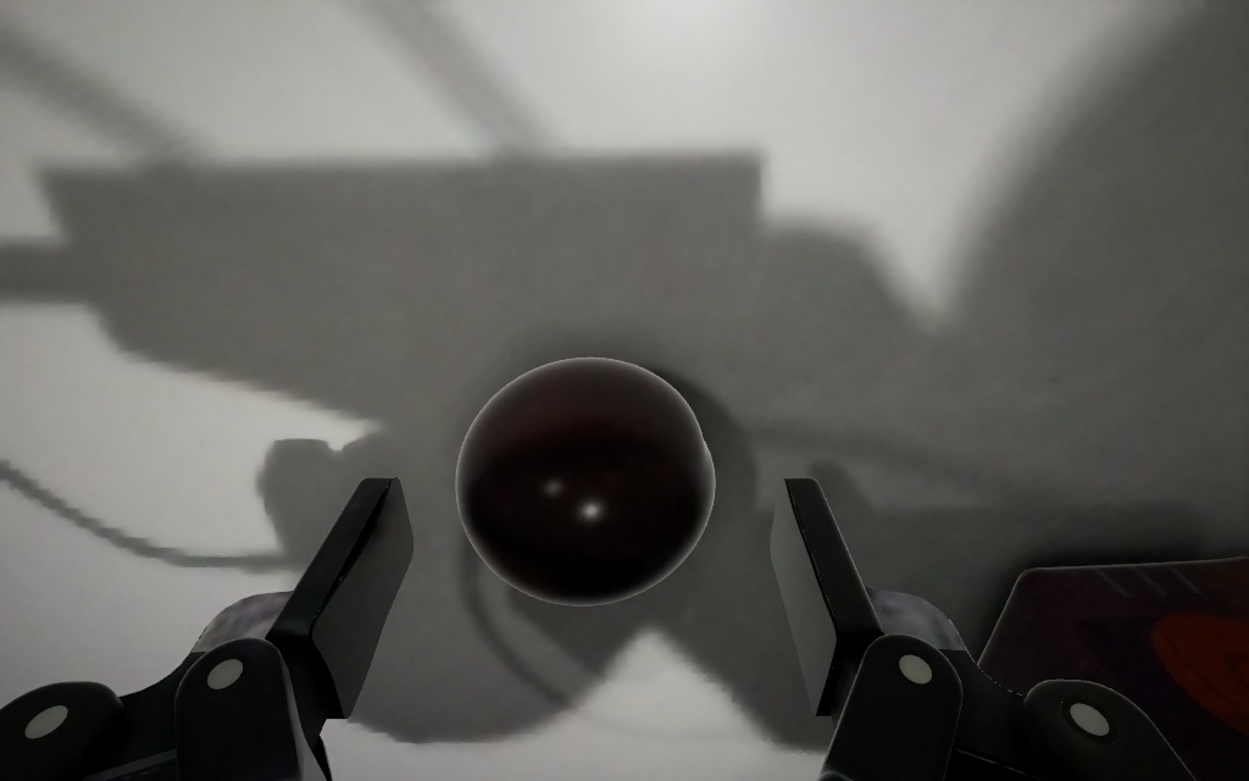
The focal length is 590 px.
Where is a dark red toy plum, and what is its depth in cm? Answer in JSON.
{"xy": [632, 454], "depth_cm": 10.3}
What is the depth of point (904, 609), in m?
0.091
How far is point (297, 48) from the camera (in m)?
0.107
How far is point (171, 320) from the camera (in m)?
0.135
